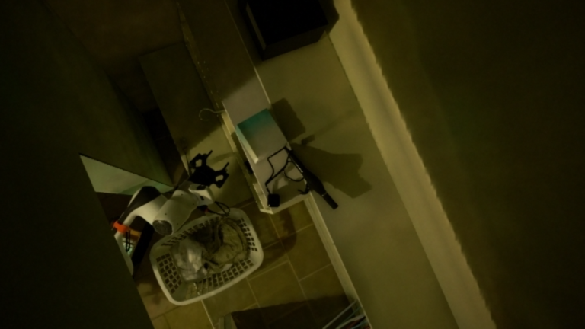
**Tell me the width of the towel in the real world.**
About 0.25 m across.

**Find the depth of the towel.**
Estimated at 2.24 m.

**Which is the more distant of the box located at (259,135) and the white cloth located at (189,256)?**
I'd go with the white cloth.

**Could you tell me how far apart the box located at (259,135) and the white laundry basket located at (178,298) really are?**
Around 1.35 m, point to point.

